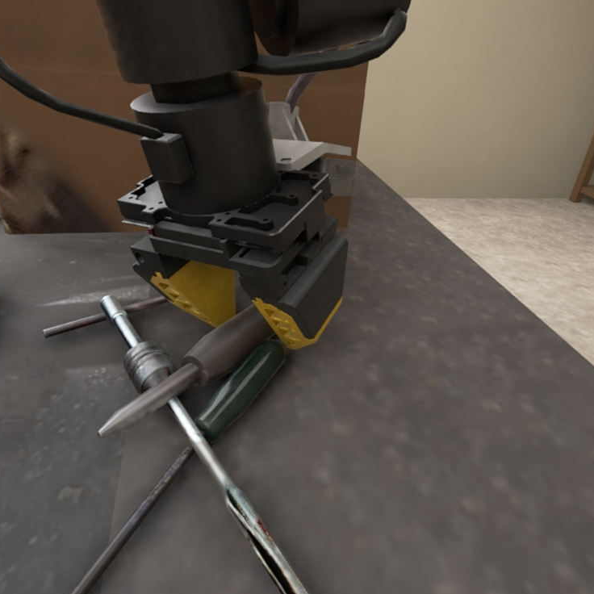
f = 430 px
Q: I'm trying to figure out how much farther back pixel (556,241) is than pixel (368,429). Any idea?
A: 138.9 cm.
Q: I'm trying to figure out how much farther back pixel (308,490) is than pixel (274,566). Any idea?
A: 4.2 cm.
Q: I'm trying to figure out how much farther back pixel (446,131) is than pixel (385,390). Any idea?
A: 152.9 cm.
